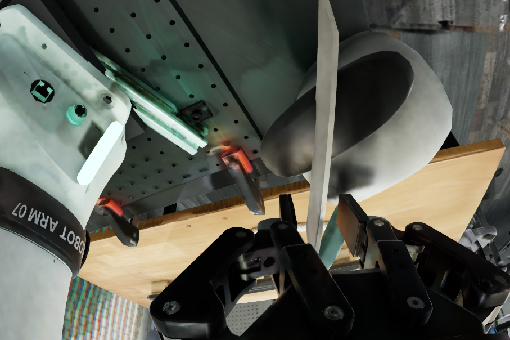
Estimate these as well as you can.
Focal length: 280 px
the surface at x=421, y=59 in-plane end effector correction ... 0.069 metres to the right and 0.096 metres up
claw alignment to the surface at x=30, y=3 ... 0.211 metres to the left and 0.164 metres up
finger-to-surface at x=111, y=156 gap ... 0.188 metres
